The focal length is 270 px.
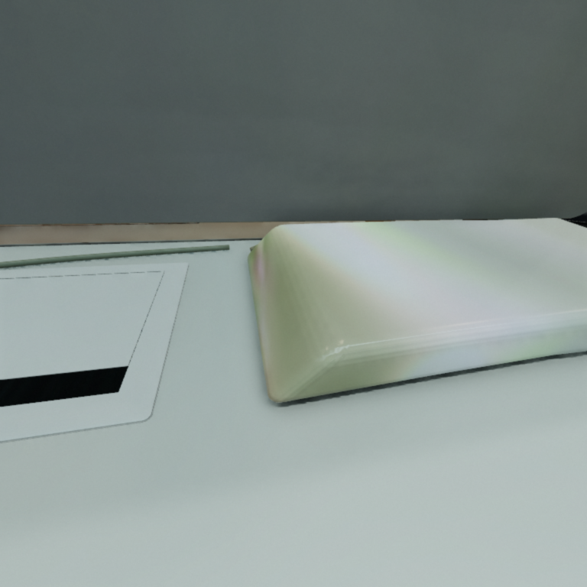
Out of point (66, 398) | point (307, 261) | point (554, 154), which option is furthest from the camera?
point (554, 154)

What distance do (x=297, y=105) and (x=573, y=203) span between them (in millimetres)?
293

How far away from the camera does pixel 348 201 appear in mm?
219

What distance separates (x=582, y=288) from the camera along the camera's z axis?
0.135 meters

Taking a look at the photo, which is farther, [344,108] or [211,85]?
[344,108]

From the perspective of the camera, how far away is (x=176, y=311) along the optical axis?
0.471 feet

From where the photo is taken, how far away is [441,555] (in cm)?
7.0

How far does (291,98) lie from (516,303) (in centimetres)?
17.4

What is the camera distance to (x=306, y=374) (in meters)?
0.094

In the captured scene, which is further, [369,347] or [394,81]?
[394,81]

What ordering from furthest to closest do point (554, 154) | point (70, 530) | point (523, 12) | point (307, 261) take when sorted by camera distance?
point (554, 154) → point (523, 12) → point (307, 261) → point (70, 530)

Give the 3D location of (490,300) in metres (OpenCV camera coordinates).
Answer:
(0.090, 0.003, 0.121)

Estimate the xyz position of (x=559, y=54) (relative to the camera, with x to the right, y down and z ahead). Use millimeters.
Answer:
(189, -169, 189)

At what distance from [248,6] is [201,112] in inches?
2.32

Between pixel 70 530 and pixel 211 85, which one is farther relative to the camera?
pixel 211 85

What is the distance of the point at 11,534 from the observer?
6.8cm

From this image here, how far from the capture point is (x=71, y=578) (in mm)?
63

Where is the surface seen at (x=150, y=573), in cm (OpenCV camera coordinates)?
(-3.4, 6.7, 6.4)

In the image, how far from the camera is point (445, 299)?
4.71 inches

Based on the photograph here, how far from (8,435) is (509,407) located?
7.14 inches

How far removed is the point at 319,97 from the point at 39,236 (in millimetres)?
236

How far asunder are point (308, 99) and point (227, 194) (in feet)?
0.272

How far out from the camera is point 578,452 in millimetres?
94
